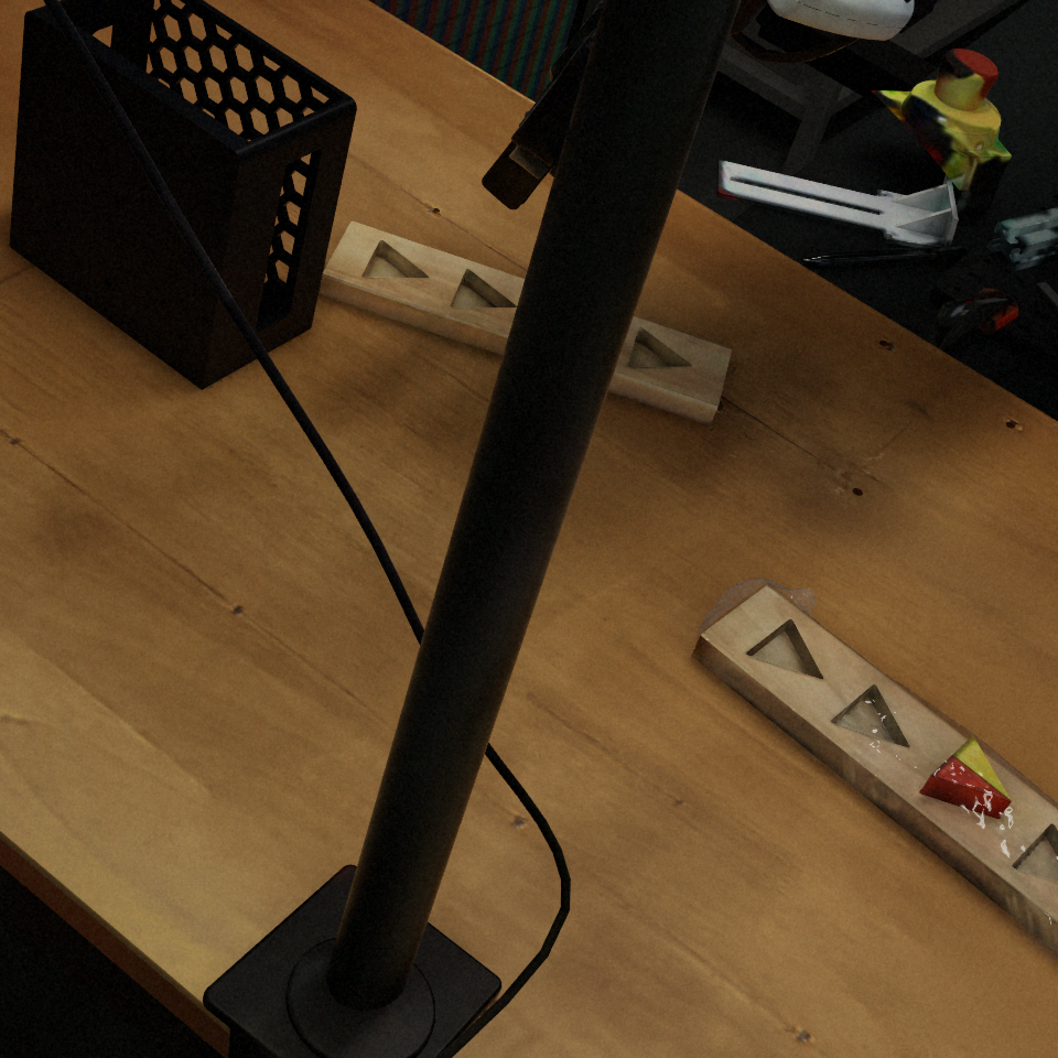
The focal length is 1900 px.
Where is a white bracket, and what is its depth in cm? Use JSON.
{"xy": [937, 226], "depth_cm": 132.1}
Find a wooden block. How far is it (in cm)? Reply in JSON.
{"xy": [920, 742], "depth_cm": 81.3}
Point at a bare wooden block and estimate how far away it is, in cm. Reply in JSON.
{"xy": [470, 315], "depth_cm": 97.3}
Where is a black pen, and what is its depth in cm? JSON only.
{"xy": [819, 259], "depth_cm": 126.8}
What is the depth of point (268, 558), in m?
0.838
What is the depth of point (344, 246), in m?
0.990
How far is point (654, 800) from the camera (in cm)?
79.0
